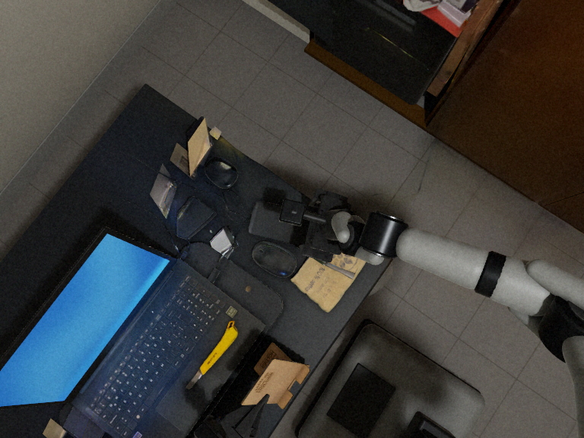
Going by depth from the camera, is the black laptop at (x=137, y=369) the nearer one relative to the surface at (x=42, y=90)?
[a] No
[b] Yes
[b] Yes
Going by depth from the camera, is the cream printed pouch at (x=332, y=284) the nearer one relative to the large tan wooden panel at (x=280, y=377)?
[a] Yes
[b] No
[b] No
Going by depth from the camera, is the surface at (x=236, y=26) the nearer one relative to the dark grey computer mouse at (x=278, y=265)?
[a] No
[b] Yes
[a] No
Going by depth from the camera, is the surface at (x=72, y=255) the nearer one relative to the surface at (x=495, y=57)?
[a] Yes
[b] No
[a] Yes
Going by depth from the camera, is the surface at (x=483, y=192) the nearer one relative to the surface at (x=219, y=150)?
[a] No
[b] Yes
[a] No
Which is closer to the camera if you compare the surface at (x=464, y=312) and the power brick at (x=203, y=215)?
[a] the power brick at (x=203, y=215)
[b] the surface at (x=464, y=312)
[a] the power brick at (x=203, y=215)
